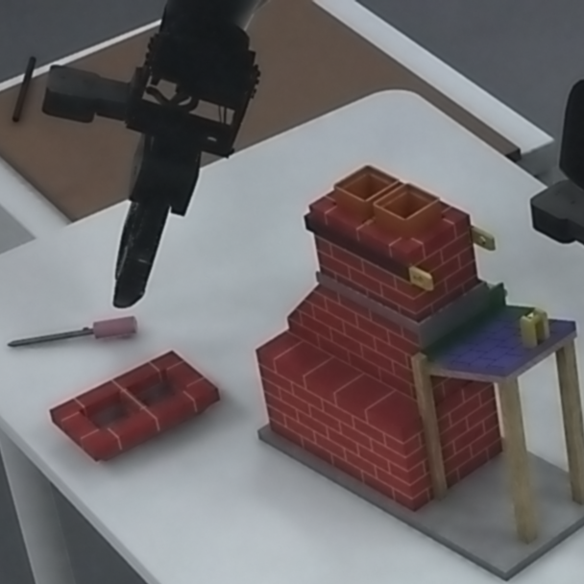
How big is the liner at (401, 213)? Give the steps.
True span ≈ 5.2 cm
Endpoints: (380, 227), (433, 195)
Span in the image = √((433 - 380)² + (227 - 195)²) = 62 px
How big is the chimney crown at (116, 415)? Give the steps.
True span ≈ 13.5 cm
Endpoints: (70, 438), (201, 374)
Span in the image = √((201 - 70)² + (438 - 374)²) = 146 px
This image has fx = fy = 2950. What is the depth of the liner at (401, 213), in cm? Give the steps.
Distance from the camera = focal length × true span / span in the image = 2950 × 5.2 / 62 = 247.4 cm
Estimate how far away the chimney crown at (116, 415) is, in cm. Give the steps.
Distance from the camera = focal length × true span / span in the image = 2950 × 13.5 / 146 = 272.8 cm
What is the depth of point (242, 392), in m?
2.730
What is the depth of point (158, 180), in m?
2.672
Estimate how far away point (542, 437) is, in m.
2.626
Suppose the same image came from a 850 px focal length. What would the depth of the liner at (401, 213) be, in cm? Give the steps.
Distance from the camera = focal length × true span / span in the image = 850 × 5.2 / 62 = 71.3 cm
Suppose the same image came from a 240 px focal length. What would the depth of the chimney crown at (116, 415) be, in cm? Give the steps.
Distance from the camera = focal length × true span / span in the image = 240 × 13.5 / 146 = 22.2 cm
